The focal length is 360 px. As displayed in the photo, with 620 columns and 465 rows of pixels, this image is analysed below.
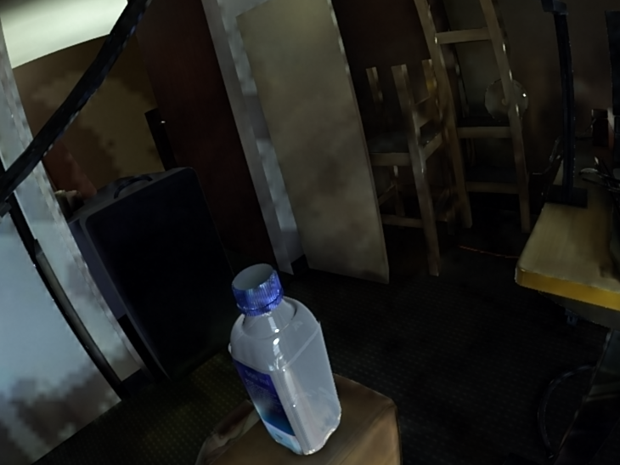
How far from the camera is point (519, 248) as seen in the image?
1666 mm

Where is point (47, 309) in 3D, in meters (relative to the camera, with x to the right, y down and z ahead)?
(-0.996, 0.270, 1.085)

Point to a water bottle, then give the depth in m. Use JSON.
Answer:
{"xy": [277, 355], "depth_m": 0.227}

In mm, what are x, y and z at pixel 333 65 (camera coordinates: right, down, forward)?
(93, -654, 1297)

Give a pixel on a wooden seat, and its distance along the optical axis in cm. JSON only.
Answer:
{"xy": [396, 144], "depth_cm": 163.1}

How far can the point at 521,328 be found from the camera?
3.924 feet

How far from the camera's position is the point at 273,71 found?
4.878ft

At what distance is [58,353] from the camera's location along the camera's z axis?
1116mm

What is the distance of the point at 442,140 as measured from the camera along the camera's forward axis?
1.726m

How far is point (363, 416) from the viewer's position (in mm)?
321

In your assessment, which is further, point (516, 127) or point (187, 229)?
point (516, 127)

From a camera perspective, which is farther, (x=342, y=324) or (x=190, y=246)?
(x=342, y=324)

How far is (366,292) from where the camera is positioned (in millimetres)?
1674

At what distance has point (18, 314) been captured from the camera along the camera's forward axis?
0.996 metres

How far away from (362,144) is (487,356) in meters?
0.945

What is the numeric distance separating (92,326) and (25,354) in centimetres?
31.5

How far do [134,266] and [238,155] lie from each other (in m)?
0.928

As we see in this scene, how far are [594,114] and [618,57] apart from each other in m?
0.261

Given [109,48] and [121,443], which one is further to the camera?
[121,443]
